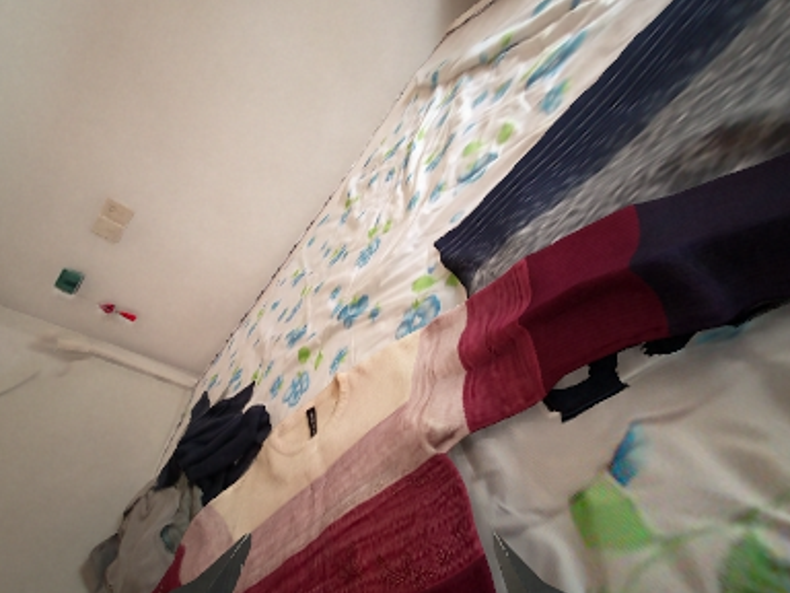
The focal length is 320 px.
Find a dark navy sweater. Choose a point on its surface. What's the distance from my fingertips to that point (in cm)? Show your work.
Where the fingertips would meet: at (372, 516), depth ≈ 14.7 cm
Dark navy sweater: at (206, 449), depth ≈ 74.9 cm
Ahead = object depth - fingertip depth = 74.9 - 14.7 = 60.2 cm
Right of the fingertips ≈ -41.3 cm
Down from the fingertips ≈ 24.6 cm
Total distance = sqrt(ahead^2 + right^2 + down^2) = sqrt(60.2^2 + (-41.3)^2 + 24.6^2) = 77.0 cm
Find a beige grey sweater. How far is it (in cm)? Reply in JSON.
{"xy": [153, 511], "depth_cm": 87.1}
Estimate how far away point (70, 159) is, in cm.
120.7
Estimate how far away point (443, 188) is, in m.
0.639
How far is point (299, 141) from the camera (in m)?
1.402
